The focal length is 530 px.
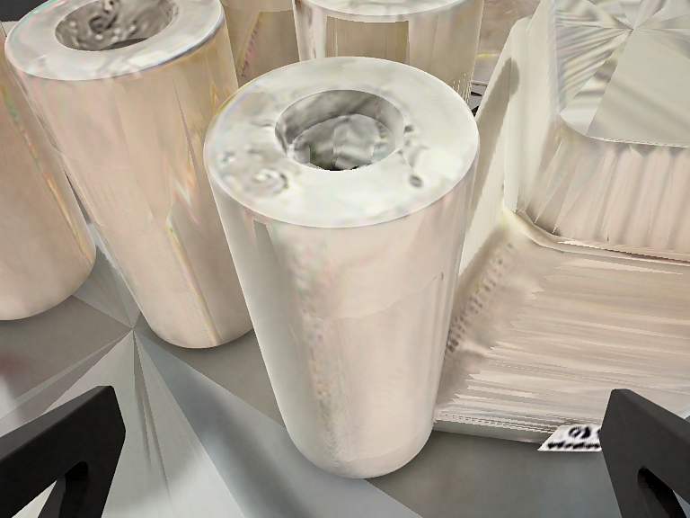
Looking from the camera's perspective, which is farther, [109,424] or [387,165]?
[387,165]

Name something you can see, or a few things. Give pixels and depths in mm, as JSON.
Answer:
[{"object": "white tightly wound roll", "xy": [327, 186], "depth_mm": 156}]

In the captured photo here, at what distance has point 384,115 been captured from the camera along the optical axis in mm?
187

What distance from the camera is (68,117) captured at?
217 millimetres

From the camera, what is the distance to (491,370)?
0.25 metres

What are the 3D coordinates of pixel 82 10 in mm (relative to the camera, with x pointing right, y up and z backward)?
(-122, 115, -245)

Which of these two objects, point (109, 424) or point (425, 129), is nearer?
point (109, 424)

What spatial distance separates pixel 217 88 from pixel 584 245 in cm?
16.8

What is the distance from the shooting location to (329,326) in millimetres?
183

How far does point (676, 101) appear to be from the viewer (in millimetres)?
186

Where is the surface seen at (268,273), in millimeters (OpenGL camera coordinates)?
(-25, -5, -172)

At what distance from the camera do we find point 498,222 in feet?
0.69

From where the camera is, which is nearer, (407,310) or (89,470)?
(89,470)

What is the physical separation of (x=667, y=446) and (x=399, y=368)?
0.428 feet

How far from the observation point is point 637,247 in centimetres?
18.9

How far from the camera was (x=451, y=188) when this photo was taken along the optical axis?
6.11 inches

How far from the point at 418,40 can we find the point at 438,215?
0.12 meters
